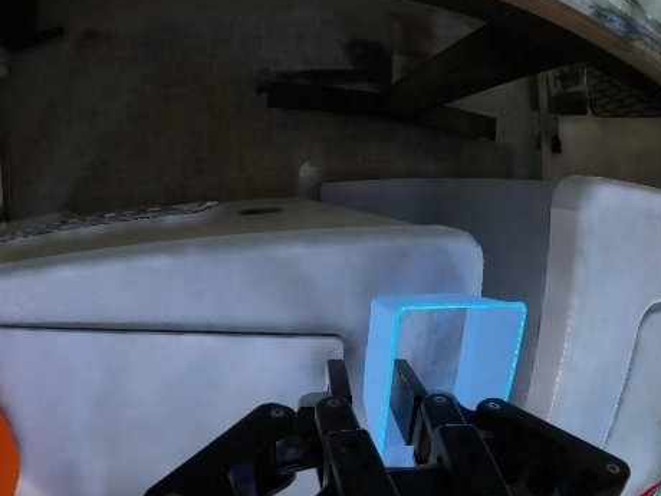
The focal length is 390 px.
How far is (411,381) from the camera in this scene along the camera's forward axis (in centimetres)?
14.2

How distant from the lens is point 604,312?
20.5cm

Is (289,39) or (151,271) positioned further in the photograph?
(289,39)

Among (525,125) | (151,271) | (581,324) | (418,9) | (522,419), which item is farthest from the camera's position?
(525,125)

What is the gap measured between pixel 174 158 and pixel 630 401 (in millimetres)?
1071

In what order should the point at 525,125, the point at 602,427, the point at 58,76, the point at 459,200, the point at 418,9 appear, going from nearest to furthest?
the point at 602,427 → the point at 459,200 → the point at 58,76 → the point at 418,9 → the point at 525,125

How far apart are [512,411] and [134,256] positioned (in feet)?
0.522

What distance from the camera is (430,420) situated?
0.362ft

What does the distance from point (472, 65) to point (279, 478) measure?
0.574 meters

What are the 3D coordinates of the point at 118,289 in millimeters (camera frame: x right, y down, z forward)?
(-92, 16, 153)

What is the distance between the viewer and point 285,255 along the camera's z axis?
16.4cm

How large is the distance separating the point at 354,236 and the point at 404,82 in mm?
681

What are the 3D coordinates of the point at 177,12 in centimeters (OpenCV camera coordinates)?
(-41.0, -69.3, 93.0)

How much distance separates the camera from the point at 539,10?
274mm

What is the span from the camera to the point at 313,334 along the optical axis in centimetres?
17.1

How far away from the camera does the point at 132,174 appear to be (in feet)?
3.212

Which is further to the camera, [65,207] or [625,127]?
[65,207]

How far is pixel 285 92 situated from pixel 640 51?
0.776m

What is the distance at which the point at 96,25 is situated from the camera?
88.7 cm

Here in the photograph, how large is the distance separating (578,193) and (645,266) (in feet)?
0.285

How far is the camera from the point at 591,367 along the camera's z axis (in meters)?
0.210

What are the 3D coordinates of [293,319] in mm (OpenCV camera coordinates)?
(-16, 31, 169)

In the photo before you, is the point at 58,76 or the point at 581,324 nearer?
the point at 581,324
